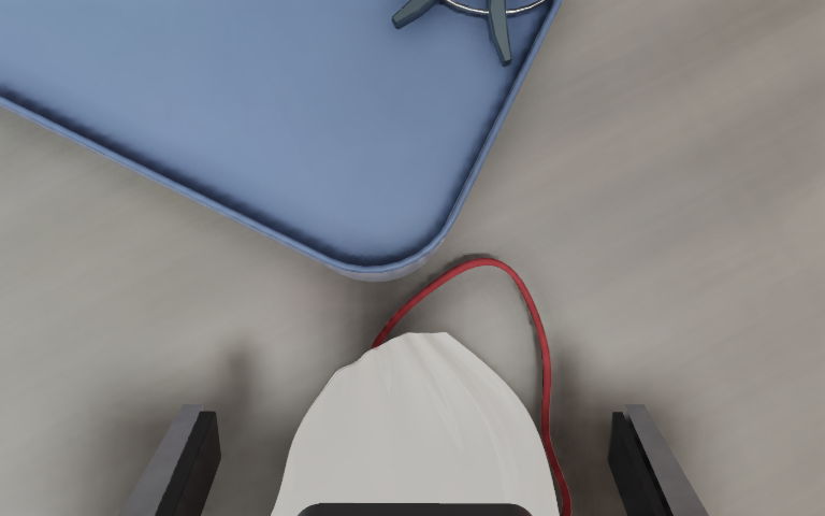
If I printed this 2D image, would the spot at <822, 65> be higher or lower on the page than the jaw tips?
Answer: higher
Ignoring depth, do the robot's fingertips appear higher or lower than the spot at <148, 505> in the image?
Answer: higher
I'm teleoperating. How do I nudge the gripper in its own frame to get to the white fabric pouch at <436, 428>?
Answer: right 0.6 centimetres, down 2.7 centimetres, forward 4.0 centimetres
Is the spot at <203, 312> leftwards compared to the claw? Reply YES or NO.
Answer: YES
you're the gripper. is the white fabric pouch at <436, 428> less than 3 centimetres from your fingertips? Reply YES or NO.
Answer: NO
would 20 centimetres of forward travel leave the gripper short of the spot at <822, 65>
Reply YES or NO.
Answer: NO
